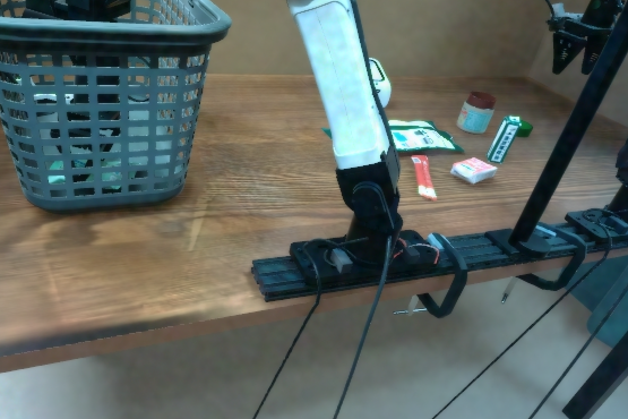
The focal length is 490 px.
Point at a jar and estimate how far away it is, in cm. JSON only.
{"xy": [479, 109], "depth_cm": 109.5}
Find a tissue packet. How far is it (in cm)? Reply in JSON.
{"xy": [483, 170], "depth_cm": 90.9}
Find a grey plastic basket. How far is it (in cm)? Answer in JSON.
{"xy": [17, 36], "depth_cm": 48.4}
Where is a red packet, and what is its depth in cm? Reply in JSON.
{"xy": [421, 165], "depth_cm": 93.5}
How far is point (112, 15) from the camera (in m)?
0.594
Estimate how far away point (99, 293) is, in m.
0.575
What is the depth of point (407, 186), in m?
0.888
